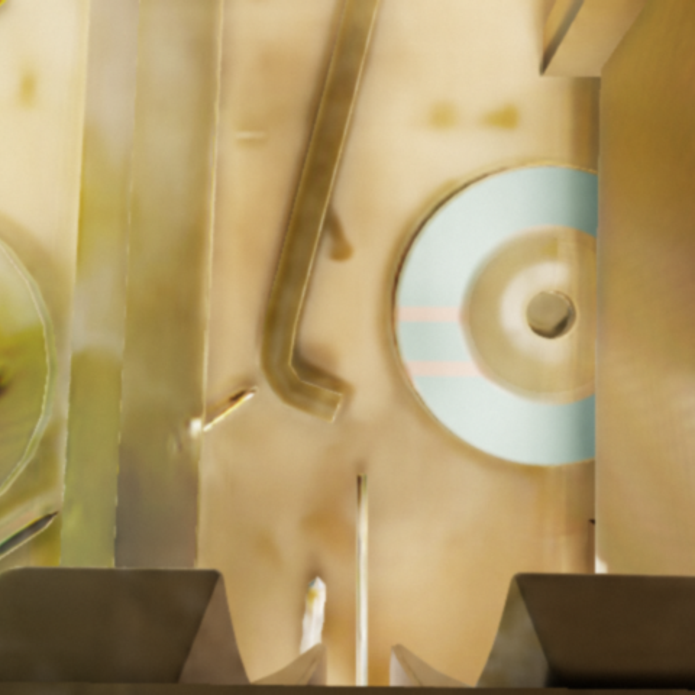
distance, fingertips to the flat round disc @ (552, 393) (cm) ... 10.0
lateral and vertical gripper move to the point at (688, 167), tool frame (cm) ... 7.3 right, then 11.5 up
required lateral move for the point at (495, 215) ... right
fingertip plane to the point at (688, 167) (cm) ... 2.8
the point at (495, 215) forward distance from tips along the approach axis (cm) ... 9.1
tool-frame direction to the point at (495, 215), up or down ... up
